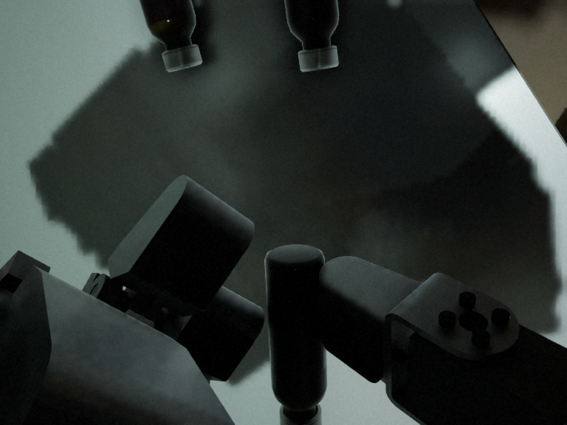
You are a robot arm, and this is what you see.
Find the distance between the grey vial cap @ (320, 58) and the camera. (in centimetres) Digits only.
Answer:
17.4
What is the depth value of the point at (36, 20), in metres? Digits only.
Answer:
0.206
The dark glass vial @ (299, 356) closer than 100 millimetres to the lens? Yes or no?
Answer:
No.
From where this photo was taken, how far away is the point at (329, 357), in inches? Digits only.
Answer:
9.1
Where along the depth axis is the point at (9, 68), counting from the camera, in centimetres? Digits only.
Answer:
21.5
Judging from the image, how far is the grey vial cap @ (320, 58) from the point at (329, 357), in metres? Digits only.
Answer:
0.132
